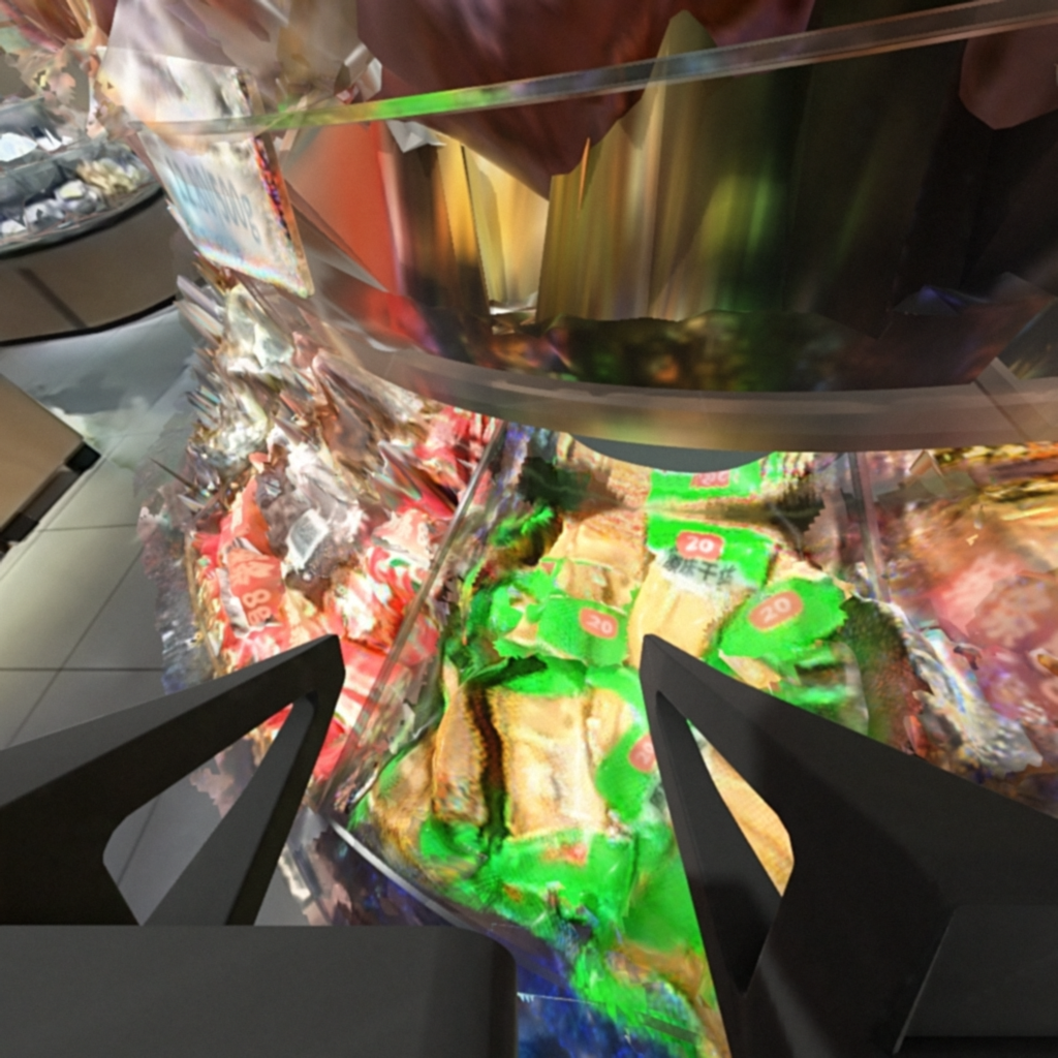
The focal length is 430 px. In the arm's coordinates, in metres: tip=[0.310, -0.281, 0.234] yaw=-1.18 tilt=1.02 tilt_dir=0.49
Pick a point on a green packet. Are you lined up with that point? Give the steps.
Green packet: pixel (571, 640)
Spot straight below the gripper: (552, 744)
Gap right in the picture ≈ 0.015 m
Gap up in the picture ≈ 0.042 m
Picture right, in the arm's axes = (cos(yaw), sin(yaw)) = (cos(-1.18), sin(-1.18)) = (0.381, -0.925)
Picture up, in the arm's axes = (-sin(yaw), cos(yaw)) = (0.925, 0.381)
Move = gap right · picture right + gap up · picture up = 0.015 · (0.381, -0.925) + 0.042 · (0.925, 0.381) = (0.045, 0.002) m
New position = tip + move = (0.310, -0.281) + (0.045, 0.002) = (0.355, -0.279) m
Distance to move = √(0.045² + 0.002²) = 0.045 m
Lined up (within 0.02 m)? 0.045 ≥ 0.02, so no
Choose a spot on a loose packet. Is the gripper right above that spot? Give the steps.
Loose packet: pixel (410, 527)
Spot straight below the gripper: (552, 744)
Gap right in the picture ≈ -0.074 m
Gap up in the picture ≈ 0.107 m
Picture right, in the arm's axes = (cos(yaw), sin(yaw)) = (cos(-1.18), sin(-1.18)) = (0.381, -0.925)
Picture up, in the arm's axes = (-sin(yaw), cos(yaw)) = (0.925, 0.381)
Move = gap right · picture right + gap up · picture up = -0.074 · (0.381, -0.925) + 0.107 · (0.925, 0.381) = (0.071, 0.109) m
New position = tip + move = (0.310, -0.281) + (0.071, 0.109) = (0.381, -0.172) m
Distance to move = √(0.071² + 0.109²) = 0.130 m
Lined up (within 0.02 m)? 0.130 ≥ 0.02, so no
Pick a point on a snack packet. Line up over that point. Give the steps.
Snack packet: pixel (301, 526)
Spot straight below the gripper: (552, 744)
Gap right in the picture ≈ -0.147 m
Gap up in the picture ≈ 0.117 m
Picture right, in the arm's axes = (cos(yaw), sin(yaw)) = (cos(-1.18), sin(-1.18)) = (0.381, -0.925)
Picture up, in the arm's axes = (-sin(yaw), cos(yaw)) = (0.925, 0.381)
Move = gap right · picture right + gap up · picture up = -0.147 · (0.381, -0.925) + 0.117 · (0.925, 0.381) = (0.052, 0.181) m
New position = tip + move = (0.310, -0.281) + (0.052, 0.181) = (0.362, -0.100) m
Distance to move = √(0.052² + 0.181²) = 0.188 m
Lined up already (within 0.02 m)? 0.188 ≥ 0.02, so no
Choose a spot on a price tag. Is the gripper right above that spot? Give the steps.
Price tag: pixel (270, 234)
Spot straight below the gripper: (552, 744)
Gap right in the picture ≈ -0.052 m
Gap up in the picture ≈ 0.098 m
Picture right, in the arm's axes = (cos(yaw), sin(yaw)) = (cos(-1.18), sin(-1.18)) = (0.381, -0.925)
Picture up, in the arm's axes = (-sin(yaw), cos(yaw)) = (0.925, 0.381)
Move = gap right · picture right + gap up · picture up = -0.052 · (0.381, -0.925) + 0.098 · (0.925, 0.381) = (0.071, 0.085) m
New position = tip + move = (0.310, -0.281) + (0.071, 0.085) = (0.381, -0.196) m
Distance to move = √(0.071² + 0.085²) = 0.111 m
Lined up (within 0.02 m)? 0.111 ≥ 0.02, so no
